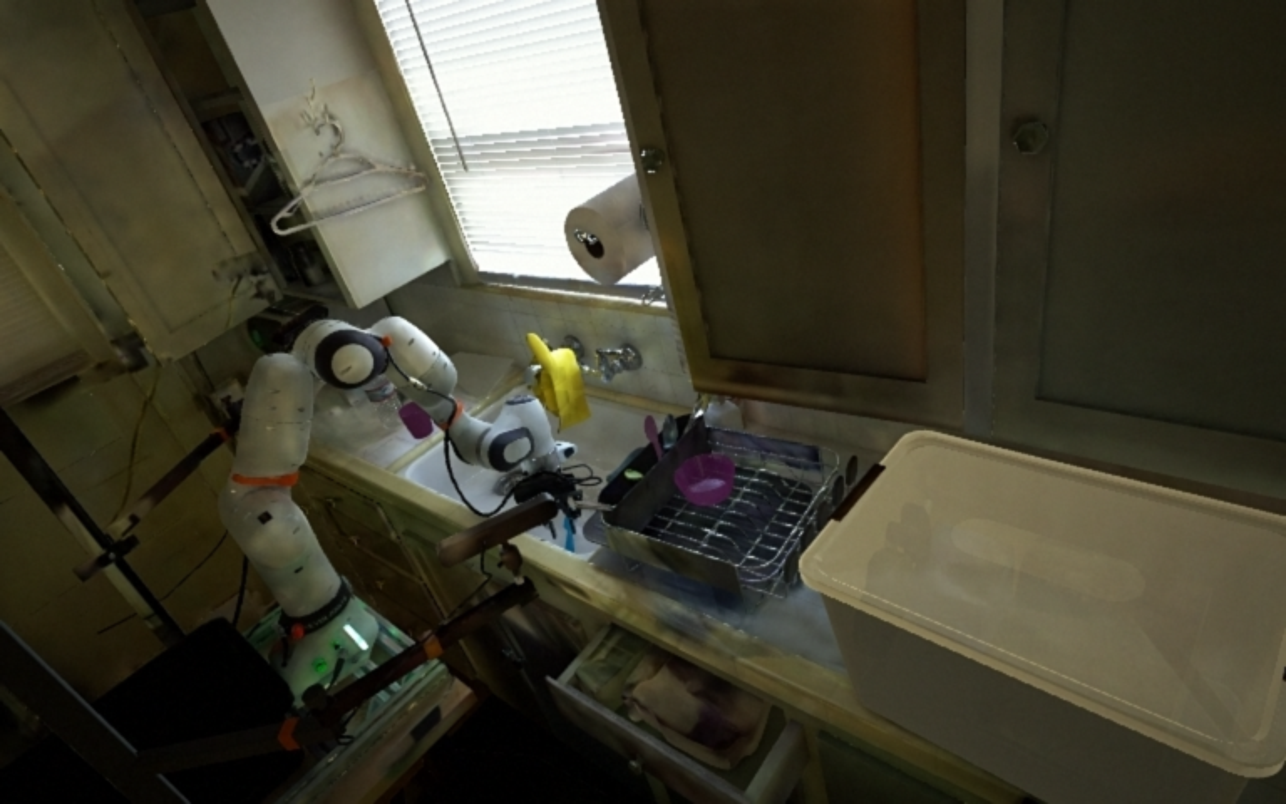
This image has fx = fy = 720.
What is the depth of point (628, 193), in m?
1.136
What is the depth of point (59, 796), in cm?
113.8
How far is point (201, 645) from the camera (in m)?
1.360
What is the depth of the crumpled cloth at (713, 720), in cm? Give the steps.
True size ≈ 21.2 cm
Opposite edges: (642, 683), (758, 743)
Apparent size = √((758 − 642)² + (743 − 683)²) = 131 px
Distance from the camera = focal length × true size ÷ apparent size = 720 × 21.2 ÷ 131 = 116.5 cm
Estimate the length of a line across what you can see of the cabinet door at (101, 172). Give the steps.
True size ≈ 39.4 cm
Opposite edges: (48, 202), (189, 125)
Apparent size = √((189 − 48)² + (202 − 125)²) = 161 px
